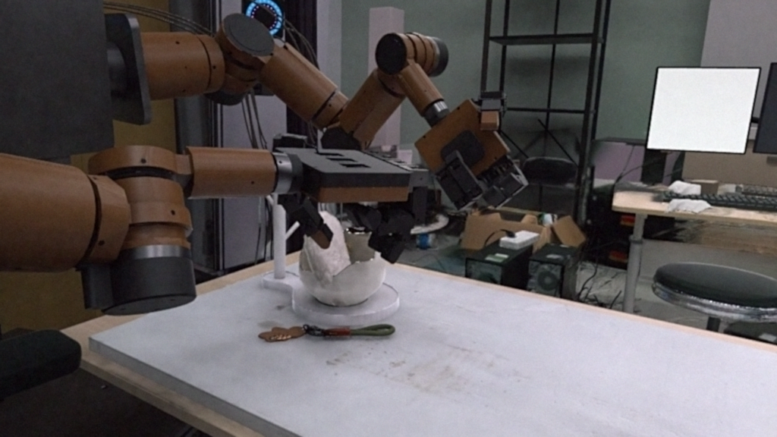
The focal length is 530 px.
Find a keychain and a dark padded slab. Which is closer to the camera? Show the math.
Keychain: at (294, 333), depth ≈ 73.1 cm
Dark padded slab: at (33, 353), depth ≈ 54.2 cm
Depths: 54.2 < 73.1
Closer to the camera: dark padded slab
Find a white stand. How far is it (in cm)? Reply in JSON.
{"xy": [304, 304], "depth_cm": 81.0}
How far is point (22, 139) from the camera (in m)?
0.79
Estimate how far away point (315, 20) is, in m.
1.85
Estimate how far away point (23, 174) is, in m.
0.37
